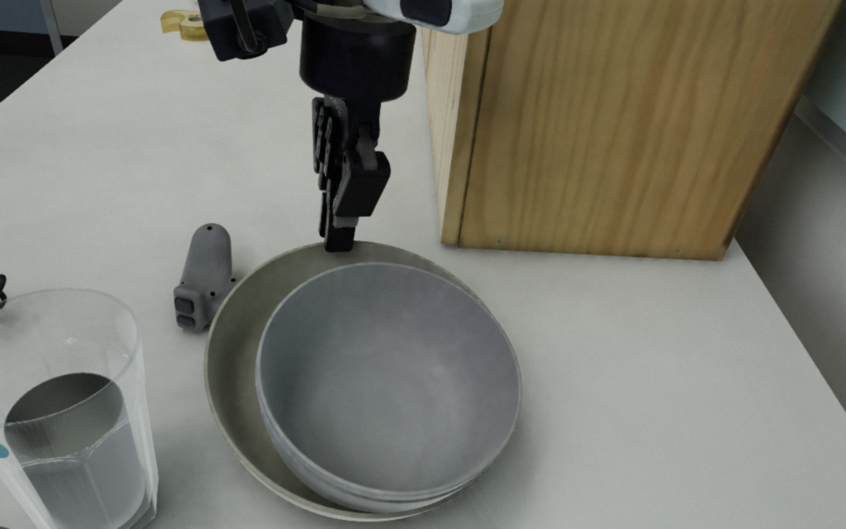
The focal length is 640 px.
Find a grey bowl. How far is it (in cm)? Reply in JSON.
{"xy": [408, 408], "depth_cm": 46.6}
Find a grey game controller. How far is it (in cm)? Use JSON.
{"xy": [209, 256], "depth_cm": 55.5}
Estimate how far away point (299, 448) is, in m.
0.419
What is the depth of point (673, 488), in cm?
46.4
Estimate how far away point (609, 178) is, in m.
0.619
